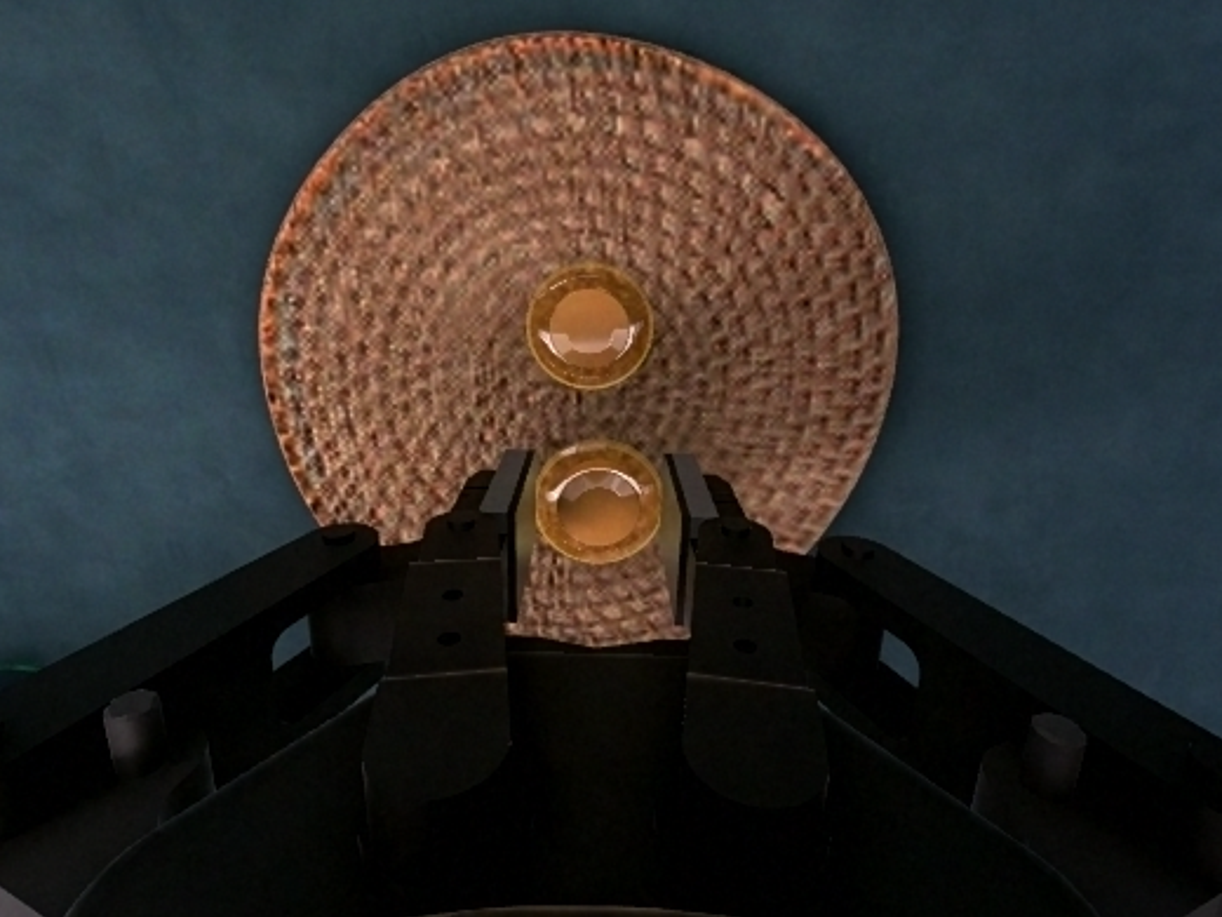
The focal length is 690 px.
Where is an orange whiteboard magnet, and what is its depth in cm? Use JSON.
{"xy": [574, 490], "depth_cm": 15.4}
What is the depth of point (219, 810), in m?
0.061
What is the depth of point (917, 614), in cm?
9.1
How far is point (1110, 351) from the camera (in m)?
0.176
